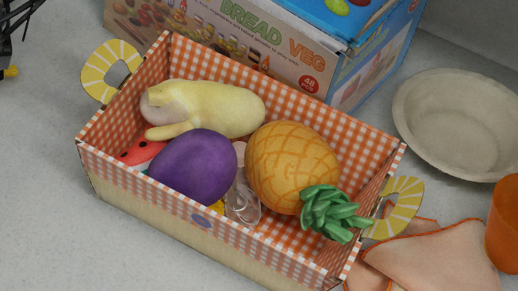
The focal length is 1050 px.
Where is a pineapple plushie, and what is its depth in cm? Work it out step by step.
Location: (288, 167)
Endpoints: (268, 208), (338, 161)
Span in pixels = √((338 - 268)² + (208 - 161)²) = 84 px
Real span ≈ 7.9 cm
Depth = focal length · real span / span in pixels = 1050 · 7.9 / 84 = 98.8 cm
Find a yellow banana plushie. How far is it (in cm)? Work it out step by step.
Location: (179, 101)
Endpoints: (140, 110), (264, 106)
Span in pixels = √((264 - 140)² + (110 - 106)²) = 124 px
Real span ≈ 12.2 cm
Depth = focal length · real span / span in pixels = 1050 · 12.2 / 124 = 103.3 cm
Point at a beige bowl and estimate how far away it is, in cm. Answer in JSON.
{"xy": [481, 141], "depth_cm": 113.7}
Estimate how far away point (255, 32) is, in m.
1.039
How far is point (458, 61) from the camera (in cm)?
122.1
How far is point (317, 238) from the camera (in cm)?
102.3
